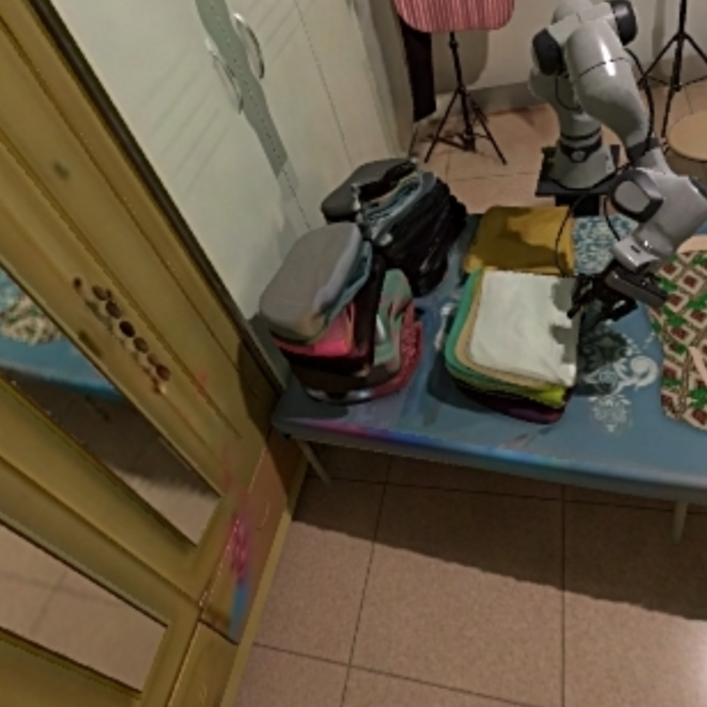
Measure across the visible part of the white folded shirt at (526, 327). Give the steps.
Real span ≈ 22.8 cm
Opposite edges: (475, 322), (578, 333)
Apparent span = √((578 - 475)² + (333 - 322)²) = 104 px
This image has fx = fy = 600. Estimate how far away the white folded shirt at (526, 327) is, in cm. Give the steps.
Depth = focal length × real span / apparent span = 600 × 22.8 / 104 = 131.5 cm
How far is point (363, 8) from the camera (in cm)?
237.8
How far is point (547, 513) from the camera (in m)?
1.646
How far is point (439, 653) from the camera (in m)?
1.500
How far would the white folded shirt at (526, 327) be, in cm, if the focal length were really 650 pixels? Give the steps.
Depth = focal length × real span / apparent span = 650 × 22.8 / 104 = 142.5 cm
